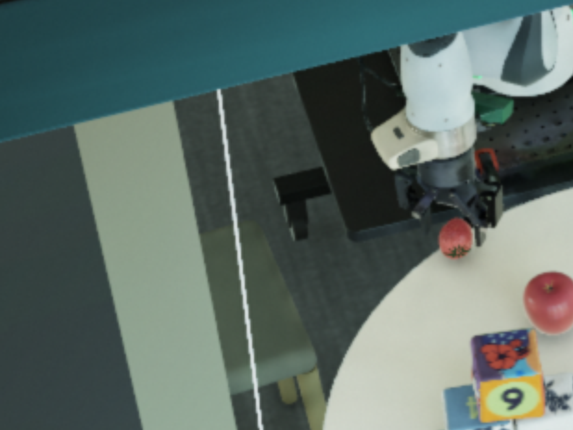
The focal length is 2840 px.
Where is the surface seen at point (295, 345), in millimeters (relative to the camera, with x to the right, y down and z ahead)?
(15, 208, 4522)

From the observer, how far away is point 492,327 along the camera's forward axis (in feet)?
12.05

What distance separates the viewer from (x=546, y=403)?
345.8 centimetres

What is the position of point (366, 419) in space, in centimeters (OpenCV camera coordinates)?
(10.0, 25.8, 358.3)

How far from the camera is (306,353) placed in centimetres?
451.4

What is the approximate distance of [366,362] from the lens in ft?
11.99

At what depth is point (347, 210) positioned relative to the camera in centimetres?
395.9

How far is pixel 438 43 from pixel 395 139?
159mm

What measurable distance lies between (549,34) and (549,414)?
486 mm

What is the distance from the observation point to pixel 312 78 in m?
4.17

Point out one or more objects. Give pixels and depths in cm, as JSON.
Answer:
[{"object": "red apple", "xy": [546, 310], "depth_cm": 359.6}]

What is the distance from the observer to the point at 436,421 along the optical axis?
3.57 meters

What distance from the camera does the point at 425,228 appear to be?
12.302 feet

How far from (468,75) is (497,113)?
5.24 inches

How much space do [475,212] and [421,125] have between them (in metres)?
0.18
